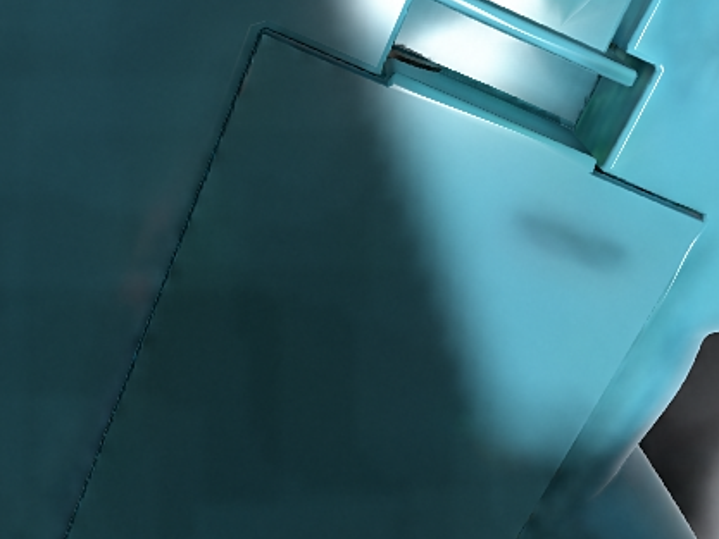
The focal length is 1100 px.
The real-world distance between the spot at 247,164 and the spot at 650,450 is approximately 0.058 m.
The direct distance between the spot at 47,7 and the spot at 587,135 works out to 0.036 m.
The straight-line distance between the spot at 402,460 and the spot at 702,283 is 0.023 m.
